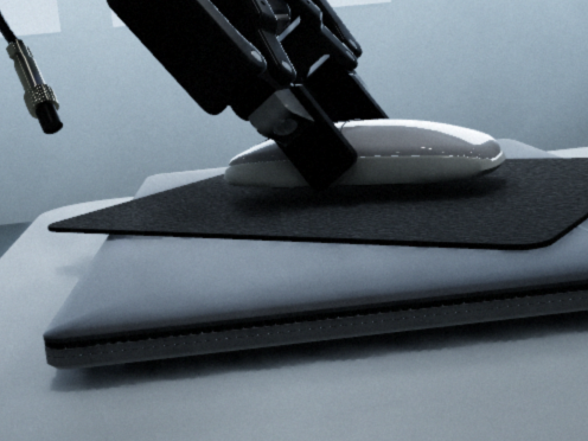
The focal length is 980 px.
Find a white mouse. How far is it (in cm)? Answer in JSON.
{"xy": [483, 154], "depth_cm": 37.2}
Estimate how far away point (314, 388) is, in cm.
24.2
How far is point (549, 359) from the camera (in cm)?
24.6
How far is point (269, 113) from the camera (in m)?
0.365
